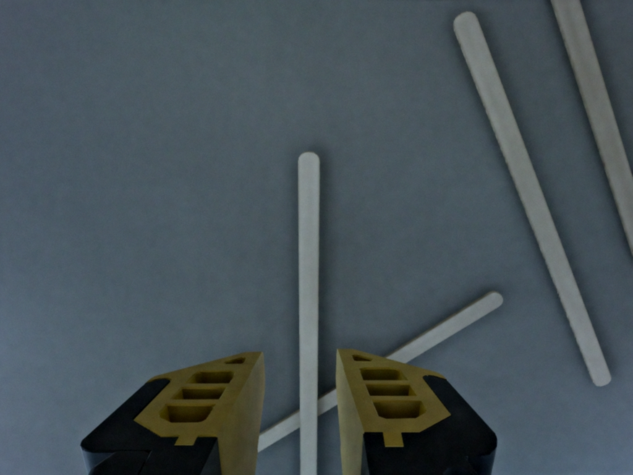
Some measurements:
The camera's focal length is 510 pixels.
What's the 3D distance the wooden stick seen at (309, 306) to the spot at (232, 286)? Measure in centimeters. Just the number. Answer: 2.6
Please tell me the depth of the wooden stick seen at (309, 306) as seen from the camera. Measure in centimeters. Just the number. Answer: 17.0
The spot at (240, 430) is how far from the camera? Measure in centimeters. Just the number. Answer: 12.3
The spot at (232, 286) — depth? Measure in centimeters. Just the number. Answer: 17.1
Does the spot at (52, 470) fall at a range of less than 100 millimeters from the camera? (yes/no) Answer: No.
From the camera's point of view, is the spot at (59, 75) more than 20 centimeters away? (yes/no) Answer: No.
